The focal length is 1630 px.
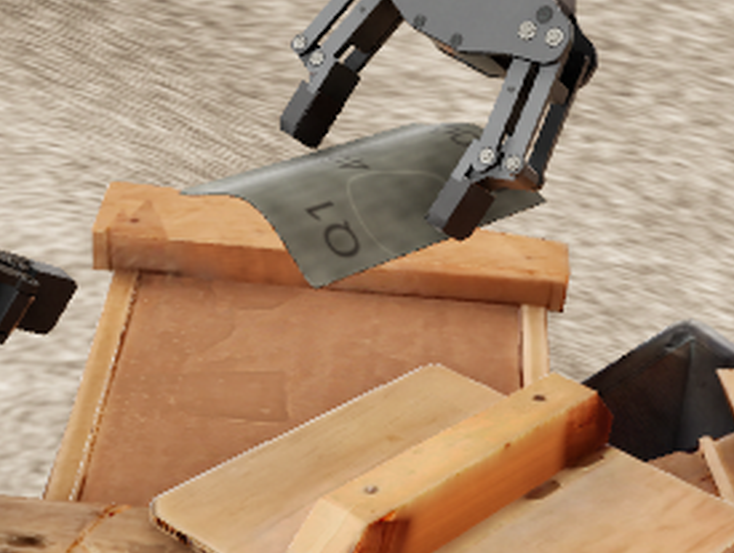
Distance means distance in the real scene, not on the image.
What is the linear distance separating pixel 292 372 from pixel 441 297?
8.0 cm

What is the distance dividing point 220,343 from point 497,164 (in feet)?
0.59

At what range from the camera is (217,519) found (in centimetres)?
53.1

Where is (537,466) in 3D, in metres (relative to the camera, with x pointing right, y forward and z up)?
(0.058, 0.560, -0.064)

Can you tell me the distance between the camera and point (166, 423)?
61.1 cm

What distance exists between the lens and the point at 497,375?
646mm

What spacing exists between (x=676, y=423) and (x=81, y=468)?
55.4cm

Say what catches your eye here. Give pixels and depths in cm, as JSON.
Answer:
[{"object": "light wooden board", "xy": [511, 538], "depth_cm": 53.5}]

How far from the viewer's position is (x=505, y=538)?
1.754 ft

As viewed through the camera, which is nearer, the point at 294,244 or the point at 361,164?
the point at 294,244

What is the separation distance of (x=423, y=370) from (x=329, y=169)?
0.13 m

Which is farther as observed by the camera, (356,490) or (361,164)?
(361,164)

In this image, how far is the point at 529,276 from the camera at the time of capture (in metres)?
0.68

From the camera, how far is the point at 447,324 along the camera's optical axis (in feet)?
2.20

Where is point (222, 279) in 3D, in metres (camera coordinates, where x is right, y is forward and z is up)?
(-0.060, 0.684, -0.001)

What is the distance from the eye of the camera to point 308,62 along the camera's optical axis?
0.56 metres

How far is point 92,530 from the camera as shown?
0.54 metres

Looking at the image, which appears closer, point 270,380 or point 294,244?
point 294,244
